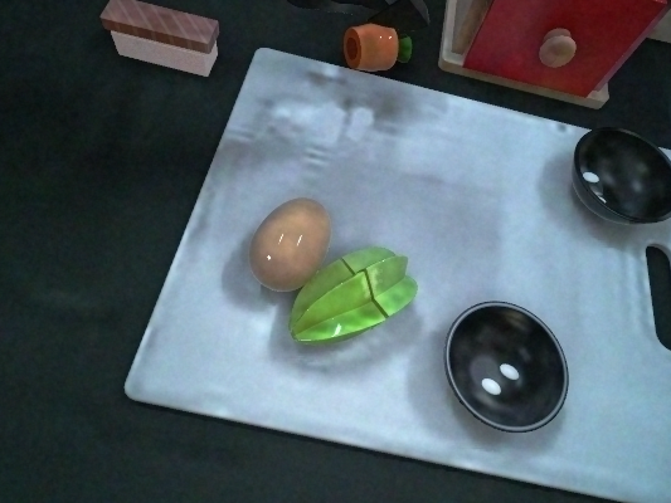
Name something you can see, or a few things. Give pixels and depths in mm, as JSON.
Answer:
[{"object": "dark bowl", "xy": [531, 377], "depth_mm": 266}, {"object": "toy carrot", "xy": [385, 45], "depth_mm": 350}, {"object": "brown egg", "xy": [290, 245], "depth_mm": 245}, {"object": "green star fruit", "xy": [338, 317], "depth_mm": 245}]

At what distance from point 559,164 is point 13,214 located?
382 millimetres

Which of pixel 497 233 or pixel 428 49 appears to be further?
pixel 428 49

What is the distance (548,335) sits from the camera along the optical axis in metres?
0.258

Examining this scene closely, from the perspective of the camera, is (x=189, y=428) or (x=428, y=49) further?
(x=428, y=49)

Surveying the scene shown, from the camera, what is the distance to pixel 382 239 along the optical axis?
302 millimetres

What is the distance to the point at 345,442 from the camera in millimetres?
246

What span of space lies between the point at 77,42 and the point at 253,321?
0.863ft

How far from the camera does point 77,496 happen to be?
228 mm

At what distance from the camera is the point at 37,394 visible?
0.245m

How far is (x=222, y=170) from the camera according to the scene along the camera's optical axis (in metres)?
0.309

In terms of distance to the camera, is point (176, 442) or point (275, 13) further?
point (275, 13)

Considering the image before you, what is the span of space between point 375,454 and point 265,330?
9.4cm

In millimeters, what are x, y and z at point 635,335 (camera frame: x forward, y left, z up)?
(295, -198, -55)

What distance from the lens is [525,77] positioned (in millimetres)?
373

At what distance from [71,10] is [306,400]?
352 millimetres

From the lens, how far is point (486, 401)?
262 millimetres

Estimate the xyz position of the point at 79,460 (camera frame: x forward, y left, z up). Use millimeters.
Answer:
(234, 130, -107)
